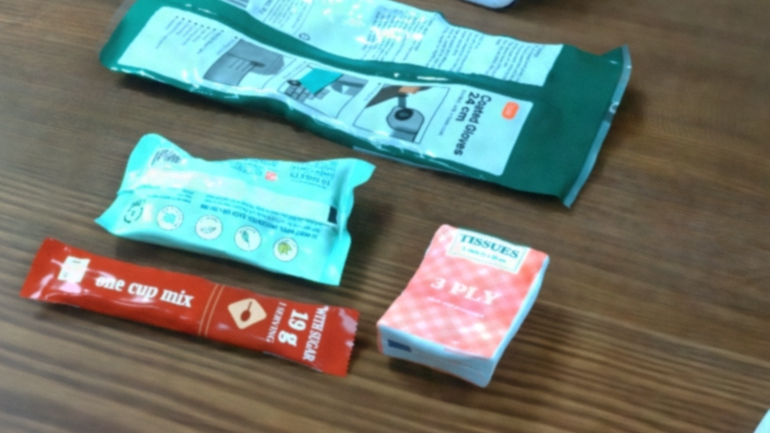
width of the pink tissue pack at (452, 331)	0.052 m
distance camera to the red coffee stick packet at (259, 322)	0.450 m
